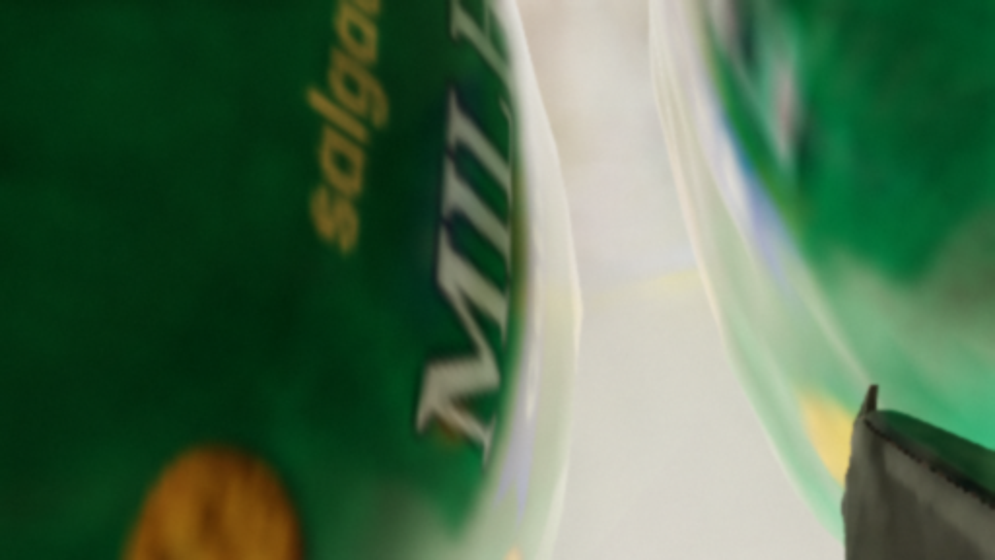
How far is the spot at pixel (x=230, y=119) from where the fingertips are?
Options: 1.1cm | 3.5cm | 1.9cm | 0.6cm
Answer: 3.5cm
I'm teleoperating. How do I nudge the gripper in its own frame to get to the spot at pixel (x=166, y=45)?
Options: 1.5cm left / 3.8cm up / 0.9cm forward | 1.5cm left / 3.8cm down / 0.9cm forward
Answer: 1.5cm left / 3.8cm up / 0.9cm forward
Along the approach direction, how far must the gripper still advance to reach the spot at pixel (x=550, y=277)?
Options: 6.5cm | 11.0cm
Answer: 6.5cm
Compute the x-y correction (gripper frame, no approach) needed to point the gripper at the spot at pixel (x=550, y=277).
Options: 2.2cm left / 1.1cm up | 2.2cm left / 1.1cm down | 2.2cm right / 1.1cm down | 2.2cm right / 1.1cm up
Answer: 2.2cm right / 1.1cm down
